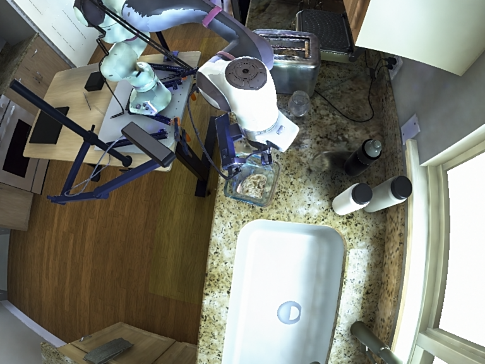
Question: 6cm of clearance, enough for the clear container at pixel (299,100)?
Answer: no

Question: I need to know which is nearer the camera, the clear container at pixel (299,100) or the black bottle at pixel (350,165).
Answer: the black bottle

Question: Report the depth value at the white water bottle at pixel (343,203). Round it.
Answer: 66cm

